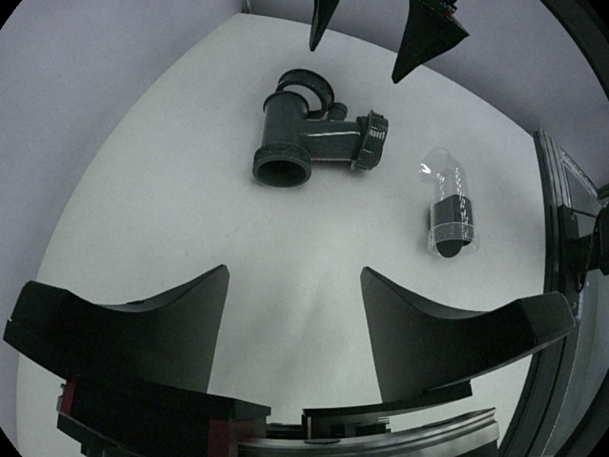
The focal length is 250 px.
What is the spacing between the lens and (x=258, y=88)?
0.31 meters

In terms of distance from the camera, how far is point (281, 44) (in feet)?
1.14

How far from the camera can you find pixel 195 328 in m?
0.10

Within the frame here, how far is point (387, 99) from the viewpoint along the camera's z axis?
0.32m

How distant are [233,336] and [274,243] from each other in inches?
3.92

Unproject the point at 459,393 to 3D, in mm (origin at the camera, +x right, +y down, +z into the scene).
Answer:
(54, 58, 62)

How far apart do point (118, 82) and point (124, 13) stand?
0.330 feet

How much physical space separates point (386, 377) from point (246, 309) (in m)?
0.16

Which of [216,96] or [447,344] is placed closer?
[447,344]

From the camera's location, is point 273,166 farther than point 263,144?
Yes

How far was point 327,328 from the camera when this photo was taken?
22.5cm

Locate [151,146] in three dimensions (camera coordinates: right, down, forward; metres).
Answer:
(-0.197, -0.105, 0.268)

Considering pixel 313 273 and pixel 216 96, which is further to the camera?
pixel 216 96

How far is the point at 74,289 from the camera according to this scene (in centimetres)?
20.5

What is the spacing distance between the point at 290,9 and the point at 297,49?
184mm

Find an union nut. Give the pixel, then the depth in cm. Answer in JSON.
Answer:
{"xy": [374, 135], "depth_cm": 22.3}

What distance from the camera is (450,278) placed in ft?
0.82

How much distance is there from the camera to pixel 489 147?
1.053ft
